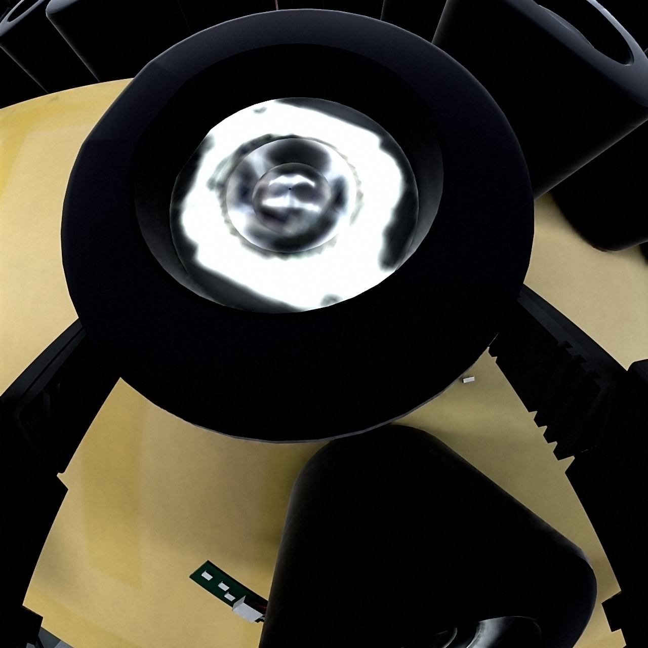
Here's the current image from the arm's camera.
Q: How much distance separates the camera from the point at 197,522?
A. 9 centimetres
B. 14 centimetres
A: B
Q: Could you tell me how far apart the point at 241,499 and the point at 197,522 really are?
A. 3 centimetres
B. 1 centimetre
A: A
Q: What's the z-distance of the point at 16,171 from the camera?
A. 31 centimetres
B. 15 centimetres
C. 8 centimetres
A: B
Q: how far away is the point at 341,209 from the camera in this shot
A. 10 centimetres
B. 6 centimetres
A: B
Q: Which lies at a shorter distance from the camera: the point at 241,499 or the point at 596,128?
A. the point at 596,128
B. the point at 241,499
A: A
